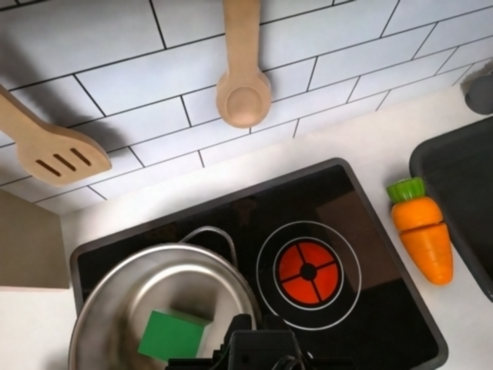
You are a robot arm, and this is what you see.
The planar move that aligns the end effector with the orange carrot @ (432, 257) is one hundred forty-one millimetres right and thirty-six millimetres up.
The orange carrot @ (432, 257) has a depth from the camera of two hundred thirty millimetres.
